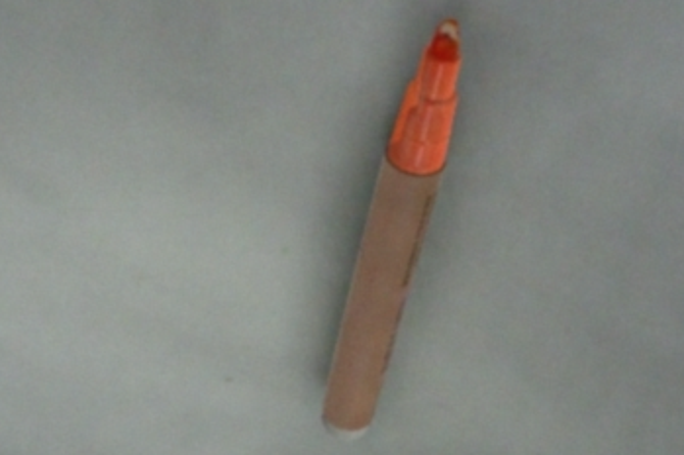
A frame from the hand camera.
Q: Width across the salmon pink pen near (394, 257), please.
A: approx. 1.1 cm
